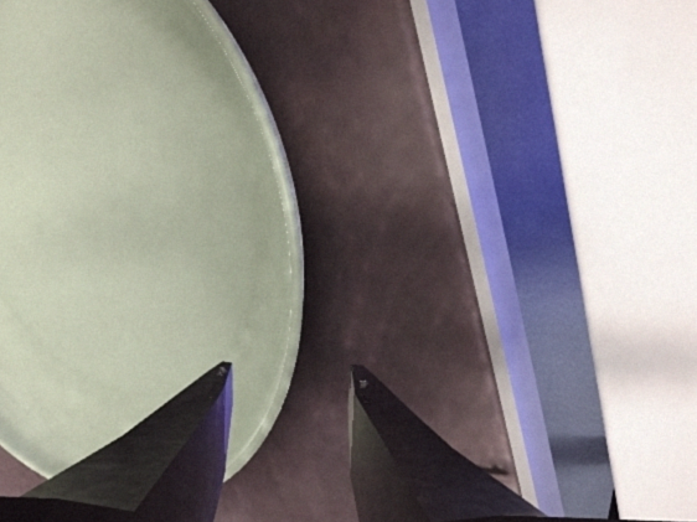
Question: Horizontal alignment with the spot at pixel (677, 486) requires moving which way, left or right? Reply in plain English.
Answer: I'm going with right.

Question: The spot at pixel (261, 161): lateral and vertical shift needed to align the TCP? (in cm) Reply in plain English.
Answer: Shift it 1.0 centimeters left and 3.5 centimeters up.

Question: Is the spot at pixel (261, 161) still farther away than 10 centimeters along the line the tool tip is pointing?
Answer: no

Question: Is the target, the spot at pixel (552, 67), left or right of where the fingers are? Reply in plain English.
Answer: Easy: right.

Question: Along the gripper's pointing direction, how far is the fingertip plane from the spot at pixel (677, 486)? (in cm) Reply in plain English.
Answer: Estimated 1.0 centimeters.

